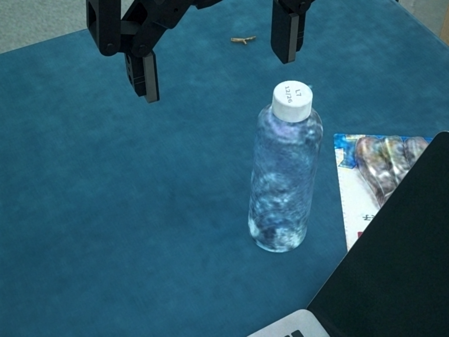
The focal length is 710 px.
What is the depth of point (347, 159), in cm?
76.2
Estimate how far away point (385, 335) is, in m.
0.567
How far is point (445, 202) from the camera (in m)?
0.531
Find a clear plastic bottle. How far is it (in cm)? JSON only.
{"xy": [291, 186], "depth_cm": 60.7}
